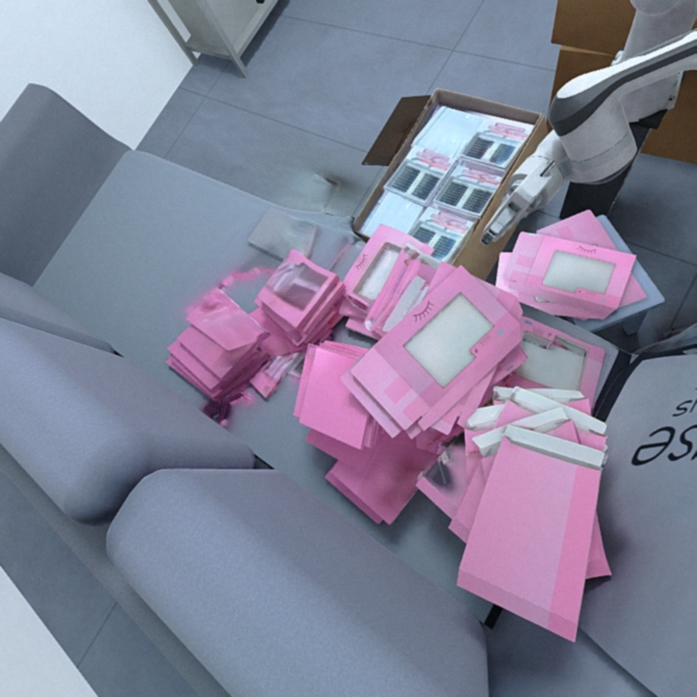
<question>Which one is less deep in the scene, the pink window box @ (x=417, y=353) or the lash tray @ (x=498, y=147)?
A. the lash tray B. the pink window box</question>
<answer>B</answer>
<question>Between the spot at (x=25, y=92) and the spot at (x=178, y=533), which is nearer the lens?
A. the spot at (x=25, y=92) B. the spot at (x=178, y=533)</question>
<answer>B</answer>
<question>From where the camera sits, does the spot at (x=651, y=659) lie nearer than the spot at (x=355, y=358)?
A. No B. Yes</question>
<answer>B</answer>
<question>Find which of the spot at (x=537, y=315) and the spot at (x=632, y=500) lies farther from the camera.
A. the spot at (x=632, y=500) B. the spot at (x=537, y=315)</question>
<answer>B</answer>
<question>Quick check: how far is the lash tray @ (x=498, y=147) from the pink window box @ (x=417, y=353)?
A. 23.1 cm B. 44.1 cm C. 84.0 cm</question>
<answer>C</answer>
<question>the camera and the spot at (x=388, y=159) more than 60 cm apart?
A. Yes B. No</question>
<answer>A</answer>
